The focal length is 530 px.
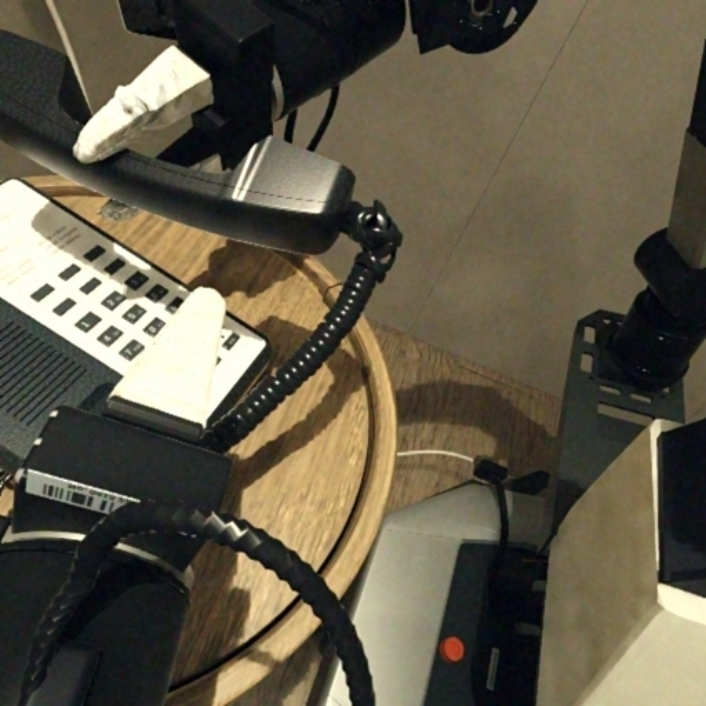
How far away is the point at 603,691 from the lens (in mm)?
307

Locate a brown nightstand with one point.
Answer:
[382,433]

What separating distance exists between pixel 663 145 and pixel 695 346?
358 millimetres

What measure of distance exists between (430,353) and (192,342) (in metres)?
1.04

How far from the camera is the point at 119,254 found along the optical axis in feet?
1.15

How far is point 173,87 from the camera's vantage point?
9.84 inches

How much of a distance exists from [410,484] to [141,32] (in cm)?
82.6

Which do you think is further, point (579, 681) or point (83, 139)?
point (579, 681)

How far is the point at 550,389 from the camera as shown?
118.5cm

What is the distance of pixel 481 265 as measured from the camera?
99.8 cm

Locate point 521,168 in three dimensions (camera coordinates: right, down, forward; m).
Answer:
(0.269, -0.293, 0.840)

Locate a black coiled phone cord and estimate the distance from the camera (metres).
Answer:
[298,368], 0.270 metres

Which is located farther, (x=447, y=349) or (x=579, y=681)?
(x=447, y=349)

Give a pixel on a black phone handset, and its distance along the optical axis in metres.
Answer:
(48, 97), 0.254 metres

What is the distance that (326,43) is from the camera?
292mm

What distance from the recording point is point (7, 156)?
56.0cm

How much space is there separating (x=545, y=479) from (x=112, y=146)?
0.74 metres

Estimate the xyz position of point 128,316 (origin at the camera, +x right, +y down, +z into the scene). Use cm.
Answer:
(-13.9, -2.3, 32.7)

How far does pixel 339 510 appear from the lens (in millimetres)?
335

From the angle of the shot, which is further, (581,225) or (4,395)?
(581,225)
